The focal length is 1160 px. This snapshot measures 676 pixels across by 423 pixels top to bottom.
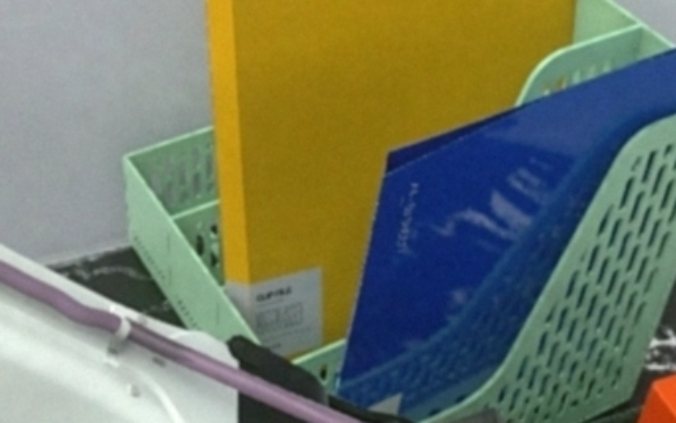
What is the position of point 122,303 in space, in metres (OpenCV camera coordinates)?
(-0.168, 0.071, 0.893)

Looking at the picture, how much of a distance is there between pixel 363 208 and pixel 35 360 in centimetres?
41.2

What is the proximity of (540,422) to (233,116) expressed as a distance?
11.78 inches

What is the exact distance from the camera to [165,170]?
95.7cm

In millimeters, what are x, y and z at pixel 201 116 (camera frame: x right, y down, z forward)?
(-111, -77, 935)

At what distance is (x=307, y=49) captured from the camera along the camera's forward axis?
0.70 metres

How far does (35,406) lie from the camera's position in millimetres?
407

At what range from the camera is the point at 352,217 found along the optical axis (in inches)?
30.92

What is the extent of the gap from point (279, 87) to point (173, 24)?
18.9 cm

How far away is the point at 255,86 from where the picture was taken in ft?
2.31

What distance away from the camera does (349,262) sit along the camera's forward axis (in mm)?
803

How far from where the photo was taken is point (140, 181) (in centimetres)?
86.3

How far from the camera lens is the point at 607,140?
644 mm
